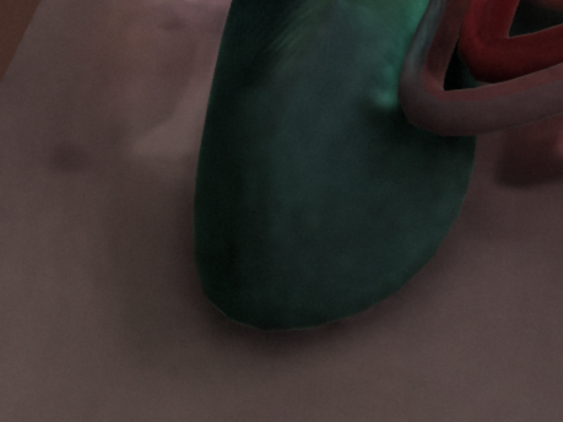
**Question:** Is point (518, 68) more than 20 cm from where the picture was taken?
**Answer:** Yes

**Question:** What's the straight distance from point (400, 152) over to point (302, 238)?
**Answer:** About 4.1 cm

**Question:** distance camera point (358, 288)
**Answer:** About 32.2 cm

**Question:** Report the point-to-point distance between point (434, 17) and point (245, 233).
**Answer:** About 9.2 cm

